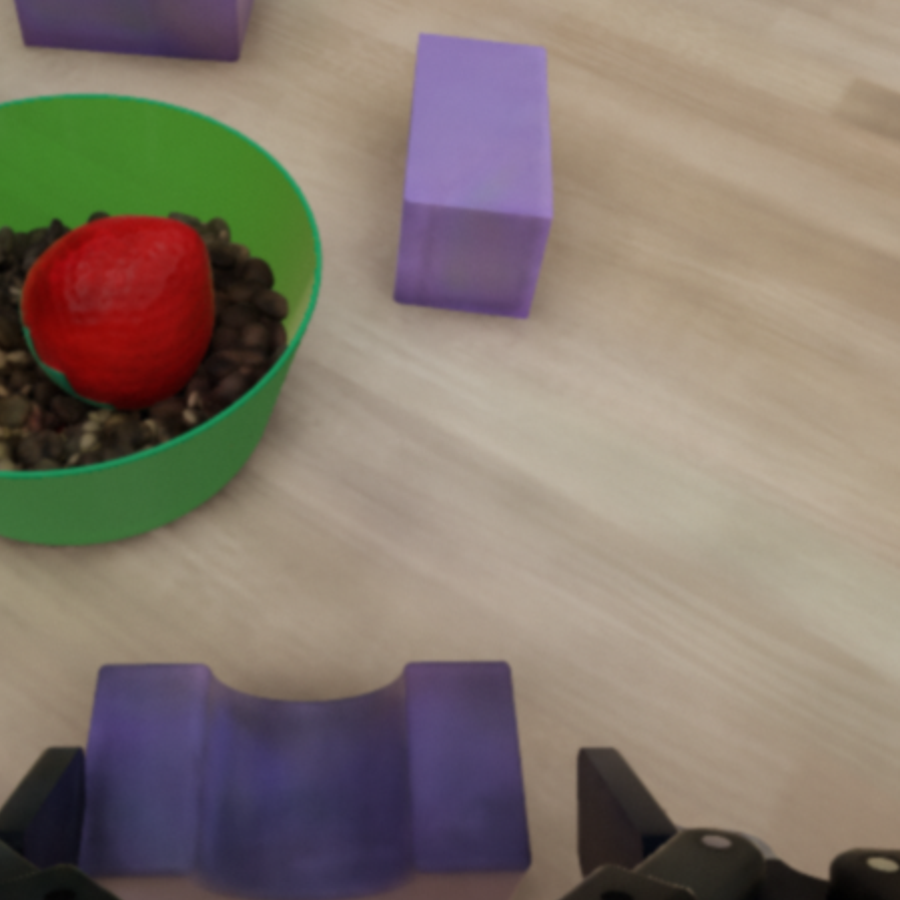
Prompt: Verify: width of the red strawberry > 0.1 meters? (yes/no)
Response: No

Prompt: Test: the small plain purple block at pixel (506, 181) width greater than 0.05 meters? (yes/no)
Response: No

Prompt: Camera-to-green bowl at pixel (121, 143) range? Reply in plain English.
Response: Judging by eye, the green bowl at pixel (121, 143) is 0.296 meters from the camera.

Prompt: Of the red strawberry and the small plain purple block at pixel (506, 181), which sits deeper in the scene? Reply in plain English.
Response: Between the red strawberry and the small plain purple block at pixel (506, 181), the more distant from the lens is the small plain purple block.

